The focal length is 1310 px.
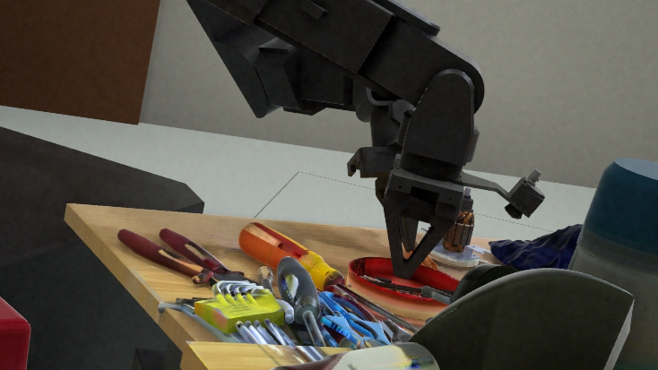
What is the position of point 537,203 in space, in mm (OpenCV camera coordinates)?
(187, 17, 1170)

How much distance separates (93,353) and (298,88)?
1.315 ft

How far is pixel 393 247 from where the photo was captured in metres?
1.190

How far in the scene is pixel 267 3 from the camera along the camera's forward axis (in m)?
1.110

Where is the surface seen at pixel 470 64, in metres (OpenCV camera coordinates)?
(0.122, -0.104, 1.134)

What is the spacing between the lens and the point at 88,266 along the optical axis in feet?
4.905

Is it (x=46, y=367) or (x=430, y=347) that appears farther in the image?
(x=46, y=367)

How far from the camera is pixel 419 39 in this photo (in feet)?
3.719

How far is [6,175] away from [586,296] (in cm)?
96.8

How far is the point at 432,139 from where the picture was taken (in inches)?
44.93

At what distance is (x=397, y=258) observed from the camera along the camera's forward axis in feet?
3.916

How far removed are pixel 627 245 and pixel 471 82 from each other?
248 mm

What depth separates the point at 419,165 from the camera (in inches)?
45.62

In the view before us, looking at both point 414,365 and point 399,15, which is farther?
point 399,15

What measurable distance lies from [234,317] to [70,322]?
556 millimetres

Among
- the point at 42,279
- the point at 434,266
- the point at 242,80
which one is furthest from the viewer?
the point at 242,80

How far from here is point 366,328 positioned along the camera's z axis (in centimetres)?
100.7
